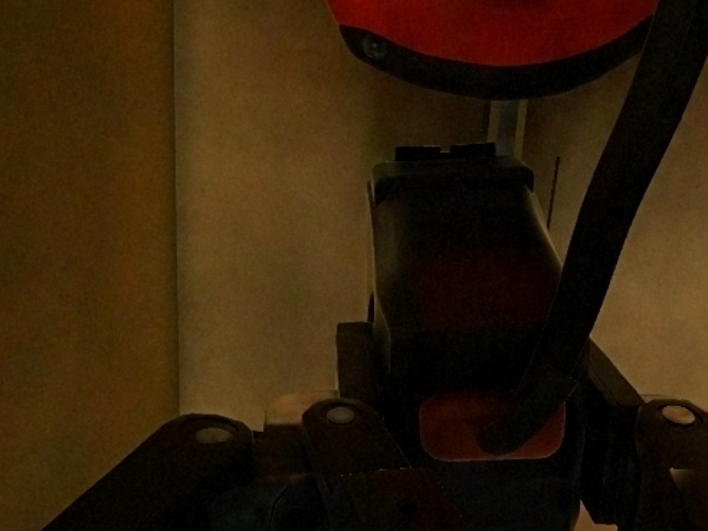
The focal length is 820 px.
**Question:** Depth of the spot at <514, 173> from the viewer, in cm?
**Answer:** Approximately 16.3 cm

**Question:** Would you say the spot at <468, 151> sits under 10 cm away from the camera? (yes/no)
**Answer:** No

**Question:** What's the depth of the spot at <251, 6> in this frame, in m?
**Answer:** Approximately 0.210 m

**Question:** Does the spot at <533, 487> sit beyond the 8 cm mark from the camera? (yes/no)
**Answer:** Yes

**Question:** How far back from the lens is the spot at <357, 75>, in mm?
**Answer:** Approximately 213 mm

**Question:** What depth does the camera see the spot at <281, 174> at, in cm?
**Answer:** Approximately 22.4 cm

